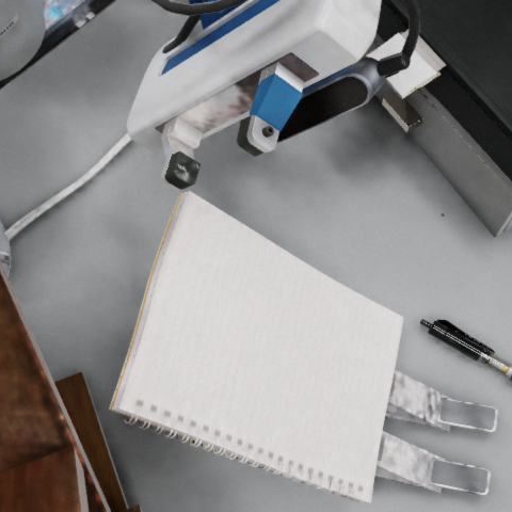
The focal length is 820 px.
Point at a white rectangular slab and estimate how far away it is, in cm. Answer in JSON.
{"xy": [232, 321], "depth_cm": 47.6}
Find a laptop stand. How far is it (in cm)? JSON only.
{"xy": [395, 460], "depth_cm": 55.4}
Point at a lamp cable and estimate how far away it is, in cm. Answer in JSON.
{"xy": [18, 225], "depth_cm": 65.6}
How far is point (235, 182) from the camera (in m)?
0.68
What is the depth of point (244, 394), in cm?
47.2
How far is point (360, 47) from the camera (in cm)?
43.7
